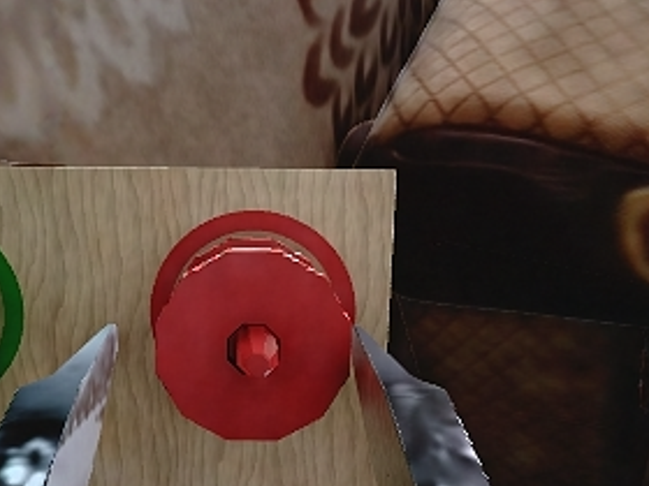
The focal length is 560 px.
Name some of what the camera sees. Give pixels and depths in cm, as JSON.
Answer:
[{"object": "red spool", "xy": [223, 394], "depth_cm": 13.0}]

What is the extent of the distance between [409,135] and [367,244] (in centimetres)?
30.3

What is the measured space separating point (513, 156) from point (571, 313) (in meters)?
0.16

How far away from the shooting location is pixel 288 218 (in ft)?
0.55

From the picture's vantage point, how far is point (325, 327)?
132 mm

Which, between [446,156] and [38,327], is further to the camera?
[446,156]

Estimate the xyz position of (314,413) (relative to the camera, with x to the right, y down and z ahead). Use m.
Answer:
(-0.003, 0.041, 0.134)

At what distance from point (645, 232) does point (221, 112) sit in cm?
30.0

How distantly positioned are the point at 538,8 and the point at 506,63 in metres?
0.09

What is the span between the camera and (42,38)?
262mm

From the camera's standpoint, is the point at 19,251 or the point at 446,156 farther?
the point at 446,156

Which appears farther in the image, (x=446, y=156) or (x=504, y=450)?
(x=504, y=450)

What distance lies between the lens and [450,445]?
100mm

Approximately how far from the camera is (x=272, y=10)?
1.452ft

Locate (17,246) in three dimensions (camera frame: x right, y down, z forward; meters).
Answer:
(-0.091, 0.001, 0.155)

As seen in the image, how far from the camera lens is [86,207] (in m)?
0.16

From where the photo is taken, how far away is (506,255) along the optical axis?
0.48m

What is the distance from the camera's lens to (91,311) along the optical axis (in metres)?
0.16
